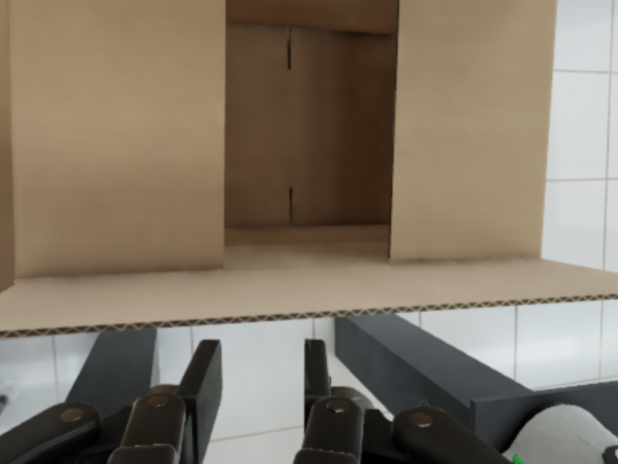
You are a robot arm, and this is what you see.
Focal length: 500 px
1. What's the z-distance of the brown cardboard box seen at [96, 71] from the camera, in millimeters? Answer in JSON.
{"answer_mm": 273}
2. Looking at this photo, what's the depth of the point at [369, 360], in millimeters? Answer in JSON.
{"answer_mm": 1132}
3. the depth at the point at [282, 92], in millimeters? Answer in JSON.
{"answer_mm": 541}
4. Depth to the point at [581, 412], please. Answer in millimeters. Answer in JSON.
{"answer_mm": 644}
